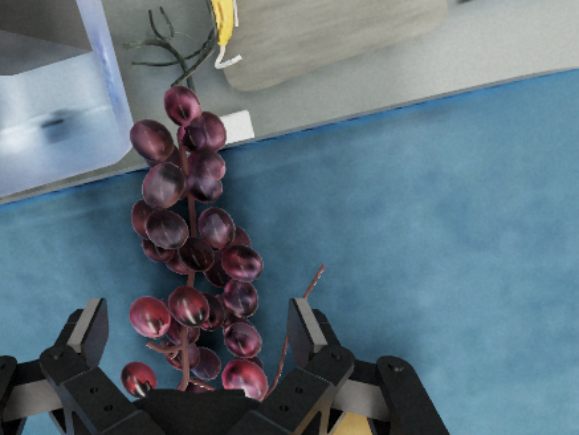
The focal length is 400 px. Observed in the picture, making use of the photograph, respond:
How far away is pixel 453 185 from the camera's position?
0.752ft

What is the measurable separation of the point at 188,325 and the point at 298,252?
76 mm

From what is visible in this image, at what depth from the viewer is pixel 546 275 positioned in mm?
260

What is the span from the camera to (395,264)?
0.238 metres

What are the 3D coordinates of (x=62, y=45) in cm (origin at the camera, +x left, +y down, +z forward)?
(29.7, -21.9, 46.3)

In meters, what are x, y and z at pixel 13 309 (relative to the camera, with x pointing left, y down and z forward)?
(0.159, 0.053, 0.196)

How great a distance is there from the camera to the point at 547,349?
0.279 meters

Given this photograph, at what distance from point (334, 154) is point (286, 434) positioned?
0.137 meters

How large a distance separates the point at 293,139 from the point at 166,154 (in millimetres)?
65

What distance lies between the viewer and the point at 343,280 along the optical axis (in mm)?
235

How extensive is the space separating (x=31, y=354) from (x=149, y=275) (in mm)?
90

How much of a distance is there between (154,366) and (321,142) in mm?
160

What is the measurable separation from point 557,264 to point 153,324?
22.0cm

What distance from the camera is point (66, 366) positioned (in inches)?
4.79

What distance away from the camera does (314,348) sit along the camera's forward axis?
15.7 centimetres

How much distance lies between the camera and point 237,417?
11.7 cm

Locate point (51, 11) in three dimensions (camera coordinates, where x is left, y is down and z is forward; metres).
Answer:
(0.298, -0.252, 0.440)

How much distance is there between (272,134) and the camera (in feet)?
0.697
